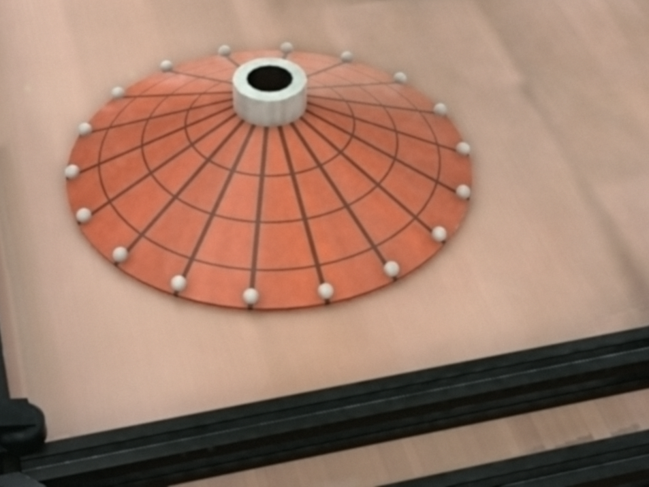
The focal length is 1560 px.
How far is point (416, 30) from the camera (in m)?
0.900
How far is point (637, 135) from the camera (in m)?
0.829
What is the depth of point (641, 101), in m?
0.854
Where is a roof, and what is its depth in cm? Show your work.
Location: (323, 174)
Edges: (66, 186), (471, 168)
Apparent size = √((471 - 66)² + (186 - 168)²) = 405 px
Real size ≈ 20.4 cm
Distance = focal length × real size / apparent size = 1560 × 20.4 / 405 = 78.6 cm
